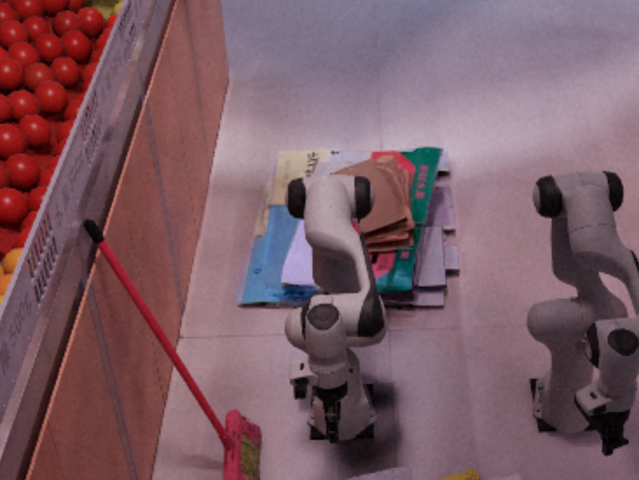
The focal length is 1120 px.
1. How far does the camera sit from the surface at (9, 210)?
2.27 m
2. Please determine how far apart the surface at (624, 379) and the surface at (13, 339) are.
1.26 m
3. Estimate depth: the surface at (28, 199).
2.36 m
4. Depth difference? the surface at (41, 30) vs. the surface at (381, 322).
0.39 m
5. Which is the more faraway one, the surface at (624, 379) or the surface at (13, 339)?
The surface at (624, 379)
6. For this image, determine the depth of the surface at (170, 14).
3.48 m
